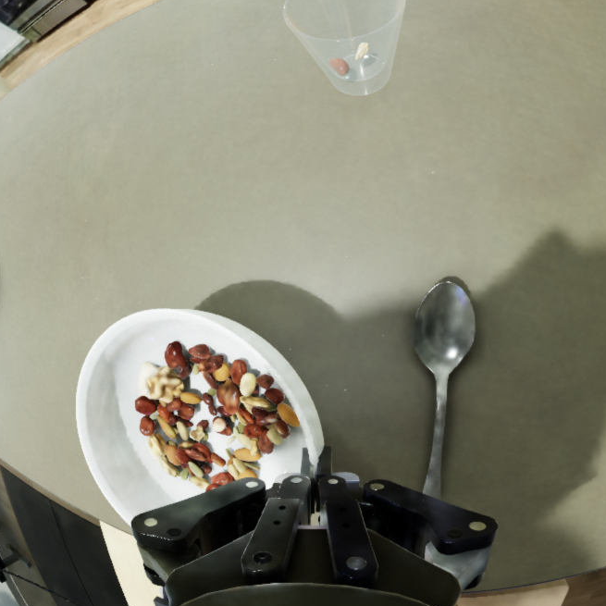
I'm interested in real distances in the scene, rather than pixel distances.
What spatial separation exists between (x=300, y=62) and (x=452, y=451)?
1.091ft

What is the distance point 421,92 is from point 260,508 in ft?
0.93

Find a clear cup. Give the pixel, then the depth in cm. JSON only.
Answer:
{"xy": [344, 44], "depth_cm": 15.7}

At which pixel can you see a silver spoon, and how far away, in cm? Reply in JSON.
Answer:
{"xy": [451, 307], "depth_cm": 21.0}

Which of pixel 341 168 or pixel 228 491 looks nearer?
pixel 228 491

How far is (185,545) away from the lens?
0.303ft

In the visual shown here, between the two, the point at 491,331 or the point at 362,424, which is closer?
the point at 491,331

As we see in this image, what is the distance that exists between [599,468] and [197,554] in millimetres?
293

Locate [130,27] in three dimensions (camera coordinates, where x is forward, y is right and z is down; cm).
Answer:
(30.4, -22.3, -34.0)

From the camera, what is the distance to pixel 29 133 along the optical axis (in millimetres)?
356

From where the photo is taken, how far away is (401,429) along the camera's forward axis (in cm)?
23.2

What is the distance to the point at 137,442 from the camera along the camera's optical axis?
0.23m

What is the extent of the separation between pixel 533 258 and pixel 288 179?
0.618 feet

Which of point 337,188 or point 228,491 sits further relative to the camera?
point 337,188

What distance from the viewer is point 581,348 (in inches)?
7.67

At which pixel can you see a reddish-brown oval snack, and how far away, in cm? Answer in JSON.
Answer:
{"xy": [237, 366], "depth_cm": 21.1}

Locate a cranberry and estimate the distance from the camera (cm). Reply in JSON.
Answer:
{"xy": [264, 379], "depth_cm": 20.3}

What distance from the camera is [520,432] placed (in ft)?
0.68

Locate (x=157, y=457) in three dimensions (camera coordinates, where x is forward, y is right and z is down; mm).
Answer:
(226, -108, 114)

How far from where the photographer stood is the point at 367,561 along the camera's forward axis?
7.9 centimetres

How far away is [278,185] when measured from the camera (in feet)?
0.83
